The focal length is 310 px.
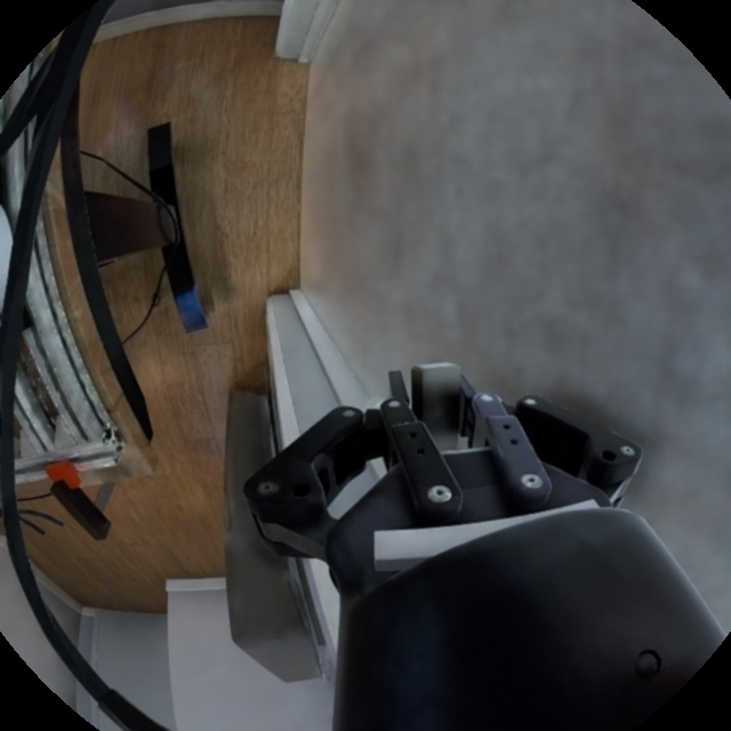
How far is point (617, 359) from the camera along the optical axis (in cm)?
9.9

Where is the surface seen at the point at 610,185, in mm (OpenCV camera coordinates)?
(101, -74, 84)

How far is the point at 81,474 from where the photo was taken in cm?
27.0

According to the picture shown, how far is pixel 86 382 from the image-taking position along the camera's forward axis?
22.7 centimetres

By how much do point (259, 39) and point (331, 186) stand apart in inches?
30.18

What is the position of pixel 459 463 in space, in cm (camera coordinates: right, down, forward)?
(2.9, 3.0, 9.1)

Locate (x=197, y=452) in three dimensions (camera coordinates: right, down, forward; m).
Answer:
(-0.701, 0.364, 1.132)

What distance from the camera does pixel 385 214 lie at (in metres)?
0.301

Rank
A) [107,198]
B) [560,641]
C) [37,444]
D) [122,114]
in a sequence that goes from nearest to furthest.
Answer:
[560,641] < [37,444] < [107,198] < [122,114]

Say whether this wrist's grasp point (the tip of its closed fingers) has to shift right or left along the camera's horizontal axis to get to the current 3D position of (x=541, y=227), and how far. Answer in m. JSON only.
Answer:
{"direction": "right", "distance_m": 0.055}

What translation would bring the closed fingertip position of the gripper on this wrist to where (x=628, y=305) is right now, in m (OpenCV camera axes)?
(0.072, -0.035, -0.081)

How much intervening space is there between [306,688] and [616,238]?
2036mm

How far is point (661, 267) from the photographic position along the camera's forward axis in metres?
0.073

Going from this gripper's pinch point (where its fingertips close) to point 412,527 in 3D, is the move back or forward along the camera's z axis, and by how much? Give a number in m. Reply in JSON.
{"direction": "back", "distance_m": 0.102}

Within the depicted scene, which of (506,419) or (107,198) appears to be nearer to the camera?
(506,419)

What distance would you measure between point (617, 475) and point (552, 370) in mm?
70

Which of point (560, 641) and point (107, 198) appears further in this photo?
point (107, 198)

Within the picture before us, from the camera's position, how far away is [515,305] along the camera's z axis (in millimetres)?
155

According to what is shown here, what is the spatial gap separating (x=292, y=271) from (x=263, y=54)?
2.543ft

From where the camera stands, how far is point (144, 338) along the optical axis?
0.877 meters

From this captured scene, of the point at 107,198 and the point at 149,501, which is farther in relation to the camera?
the point at 149,501

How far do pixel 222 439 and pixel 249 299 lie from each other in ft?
1.908

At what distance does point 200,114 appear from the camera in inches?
24.88

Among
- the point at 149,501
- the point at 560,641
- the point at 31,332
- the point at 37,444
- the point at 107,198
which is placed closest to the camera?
the point at 560,641

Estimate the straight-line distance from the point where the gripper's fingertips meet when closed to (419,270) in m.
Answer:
0.123

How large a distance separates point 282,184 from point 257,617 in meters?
1.081

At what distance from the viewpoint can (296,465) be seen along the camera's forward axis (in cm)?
9.0
